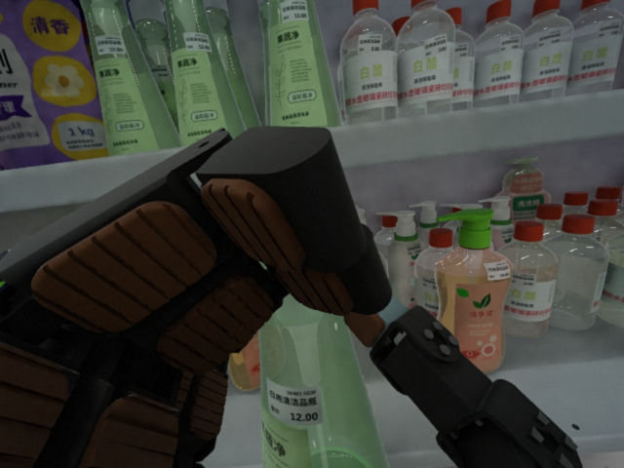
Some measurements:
- sensor-to-point at (x=540, y=87) distance: 392 mm
- the point at (x=601, y=365) depth estimate: 311 mm
- depth at the point at (x=384, y=177): 502 mm
- d_depth(the point at (x=552, y=109), the point at (x=158, y=343)): 98 mm
- nearer to lens (the point at (x=554, y=463) / the point at (x=600, y=280)): the point at (x=554, y=463)
